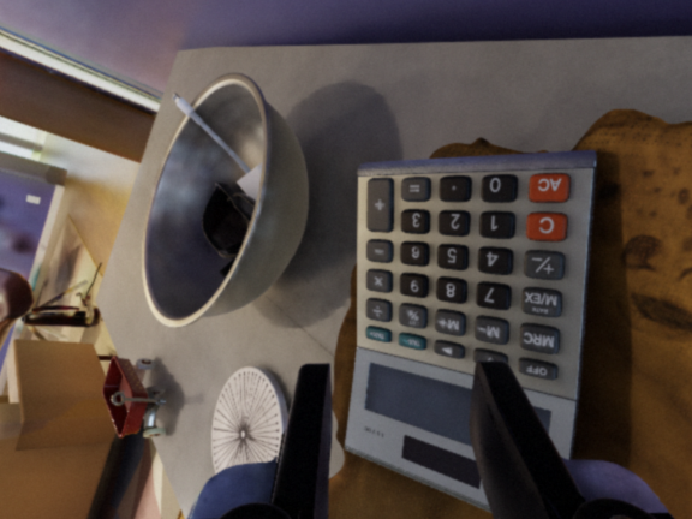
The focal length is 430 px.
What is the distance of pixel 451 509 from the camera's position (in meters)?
0.196

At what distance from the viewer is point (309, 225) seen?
13.65 inches

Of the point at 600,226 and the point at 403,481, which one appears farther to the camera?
the point at 403,481

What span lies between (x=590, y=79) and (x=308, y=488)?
8.77 inches

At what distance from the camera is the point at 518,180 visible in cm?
15.7

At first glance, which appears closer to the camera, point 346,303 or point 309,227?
point 346,303

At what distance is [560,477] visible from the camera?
2.47 inches

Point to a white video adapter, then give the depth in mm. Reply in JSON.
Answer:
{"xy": [246, 184], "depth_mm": 388}

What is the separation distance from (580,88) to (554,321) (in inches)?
4.92

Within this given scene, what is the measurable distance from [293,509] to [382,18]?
32.6cm

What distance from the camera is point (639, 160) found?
138 mm

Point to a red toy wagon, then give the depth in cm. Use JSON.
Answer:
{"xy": [130, 415], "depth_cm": 42.9}

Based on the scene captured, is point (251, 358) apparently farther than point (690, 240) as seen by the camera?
Yes

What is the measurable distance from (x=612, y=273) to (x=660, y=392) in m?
0.044

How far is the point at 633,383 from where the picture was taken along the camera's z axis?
0.508ft

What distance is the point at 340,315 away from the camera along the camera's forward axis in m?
0.300

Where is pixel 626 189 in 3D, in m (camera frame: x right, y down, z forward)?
(0.096, -0.024, 0.143)

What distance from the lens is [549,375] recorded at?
0.155m

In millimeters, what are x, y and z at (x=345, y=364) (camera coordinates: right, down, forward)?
(0, 55, 225)
